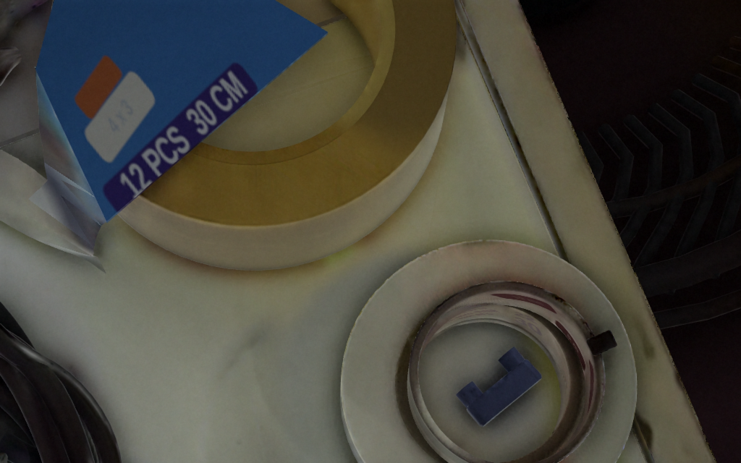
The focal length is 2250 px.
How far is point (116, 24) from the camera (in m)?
0.48
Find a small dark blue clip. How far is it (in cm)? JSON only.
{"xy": [512, 386], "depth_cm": 51.2}
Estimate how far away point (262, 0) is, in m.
0.49
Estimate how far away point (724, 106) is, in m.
0.81
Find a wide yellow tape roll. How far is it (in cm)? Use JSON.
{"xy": [380, 150], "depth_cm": 48.1}
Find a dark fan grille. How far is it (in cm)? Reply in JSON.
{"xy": [654, 275], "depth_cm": 73.5}
